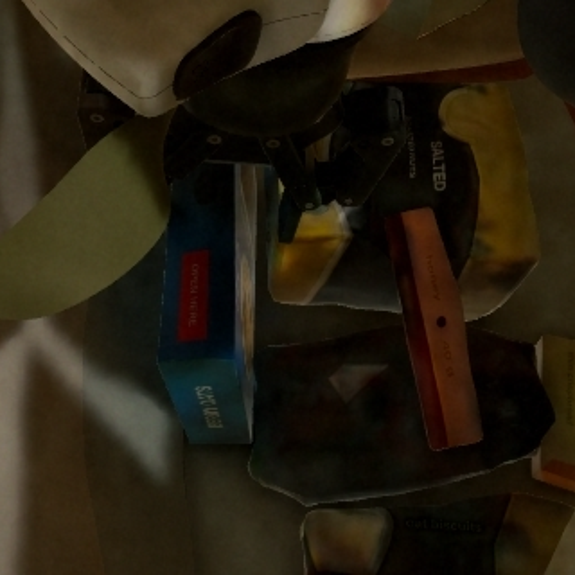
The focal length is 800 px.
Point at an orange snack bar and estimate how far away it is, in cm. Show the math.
Location: (448, 365)
Edges: (412, 210), (458, 445)
Span in the image = sqrt((458 - 412)^2 + (445 - 210)^2) = 239 px
True span ≈ 13.1 cm
Distance from the camera = focal length * true span / span in the image = 800 * 13.1 / 239 = 43.8 cm
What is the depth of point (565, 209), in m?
0.56
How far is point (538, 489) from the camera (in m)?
0.48
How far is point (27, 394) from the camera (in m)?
0.32
